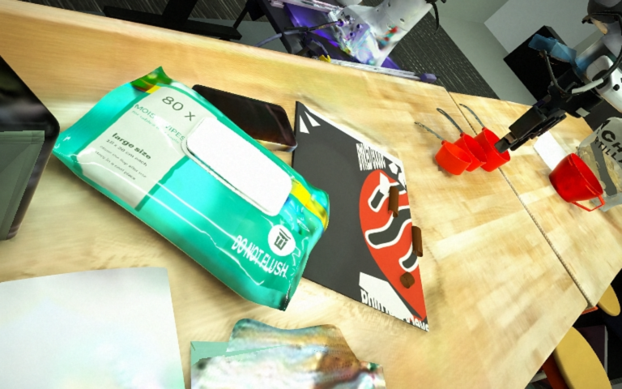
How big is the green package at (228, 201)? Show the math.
Actual size: about 23.1 cm
Edge pixels: (96, 104), (307, 259)
Apparent size = sqrt((307 - 96)^2 + (259 - 104)^2) = 262 px
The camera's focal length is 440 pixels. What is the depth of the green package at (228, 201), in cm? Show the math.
Depth = focal length * actual size / apparent size = 440 * 23.1 / 262 = 38.8 cm
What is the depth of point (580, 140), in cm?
185.4
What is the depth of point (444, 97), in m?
1.063
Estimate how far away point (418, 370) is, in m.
0.500
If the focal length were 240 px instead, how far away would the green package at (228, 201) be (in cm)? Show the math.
Depth = focal length * actual size / apparent size = 240 * 23.1 / 262 = 21.2 cm
